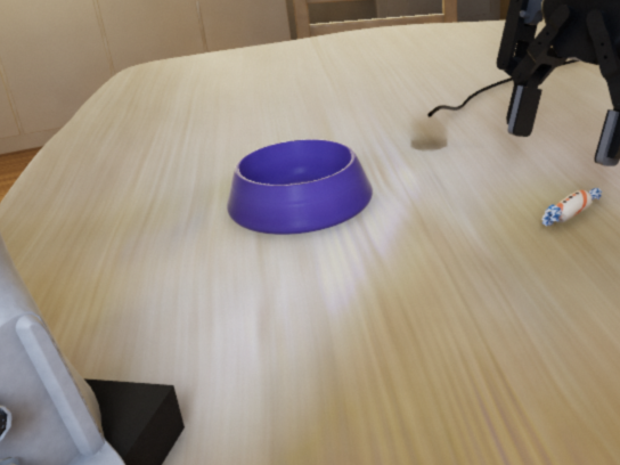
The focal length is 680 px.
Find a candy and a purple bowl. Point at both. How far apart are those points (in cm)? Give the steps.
Candy: pixel (568, 204), depth ≈ 50.7 cm
Purple bowl: pixel (318, 200), depth ≈ 51.7 cm
Offset across the image ≈ 18.8 cm
Depth offset = 51.7 − 50.7 = 1.0 cm
Distance = √(offset across the image² + depth offset²) = √(18.8² + 1.0²) = 18.8 cm
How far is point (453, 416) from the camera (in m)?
0.34
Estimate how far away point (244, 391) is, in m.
0.36
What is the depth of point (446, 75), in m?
0.89
